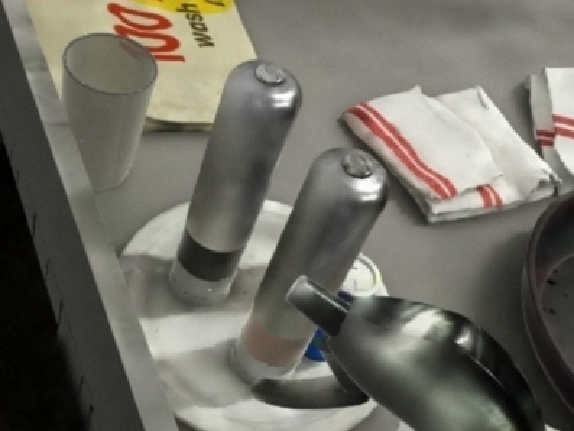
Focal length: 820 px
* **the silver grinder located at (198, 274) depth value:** 61 centimeters
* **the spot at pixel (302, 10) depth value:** 96 centimeters
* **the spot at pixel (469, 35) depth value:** 102 centimeters
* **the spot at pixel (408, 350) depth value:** 29 centimeters
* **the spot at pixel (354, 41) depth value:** 94 centimeters
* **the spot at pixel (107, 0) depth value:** 82 centimeters
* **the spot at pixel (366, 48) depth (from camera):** 94 centimeters
